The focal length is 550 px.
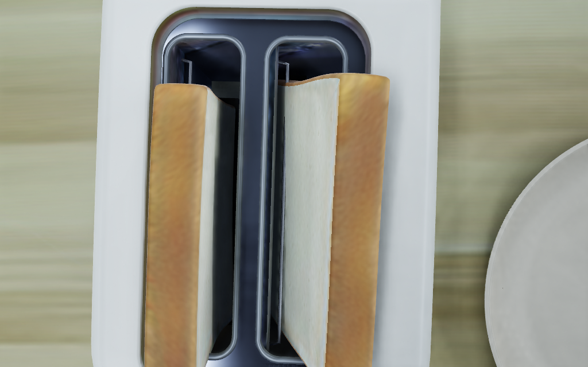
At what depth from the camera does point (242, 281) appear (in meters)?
0.223

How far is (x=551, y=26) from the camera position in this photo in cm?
36.1

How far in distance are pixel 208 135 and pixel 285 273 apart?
73 mm

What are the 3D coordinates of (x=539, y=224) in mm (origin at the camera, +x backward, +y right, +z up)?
(-354, 157, -26)

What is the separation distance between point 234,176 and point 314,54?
78mm

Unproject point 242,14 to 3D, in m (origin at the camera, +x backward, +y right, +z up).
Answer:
(-0.221, -0.021, 0.068)

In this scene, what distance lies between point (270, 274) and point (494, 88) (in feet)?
0.710

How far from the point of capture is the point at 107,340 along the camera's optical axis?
21.3 cm

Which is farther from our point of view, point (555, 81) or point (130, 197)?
point (555, 81)

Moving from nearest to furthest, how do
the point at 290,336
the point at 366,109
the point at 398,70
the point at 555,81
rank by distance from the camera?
the point at 366,109, the point at 398,70, the point at 290,336, the point at 555,81

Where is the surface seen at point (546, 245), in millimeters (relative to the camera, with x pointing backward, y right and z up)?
(-355, 162, -40)

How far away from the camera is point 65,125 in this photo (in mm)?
375

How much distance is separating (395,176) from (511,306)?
0.193 metres

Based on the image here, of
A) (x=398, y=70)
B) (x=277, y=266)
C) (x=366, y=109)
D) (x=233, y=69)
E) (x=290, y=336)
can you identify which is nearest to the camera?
(x=366, y=109)

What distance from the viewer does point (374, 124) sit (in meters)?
0.179

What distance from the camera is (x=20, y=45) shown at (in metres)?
0.377

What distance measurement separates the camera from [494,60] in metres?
0.363

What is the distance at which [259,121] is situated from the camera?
0.732 feet

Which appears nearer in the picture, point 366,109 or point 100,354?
point 366,109

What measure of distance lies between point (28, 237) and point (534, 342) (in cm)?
34.1

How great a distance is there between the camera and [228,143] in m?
0.271

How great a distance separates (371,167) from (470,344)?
0.229 metres

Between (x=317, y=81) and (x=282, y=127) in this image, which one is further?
(x=282, y=127)
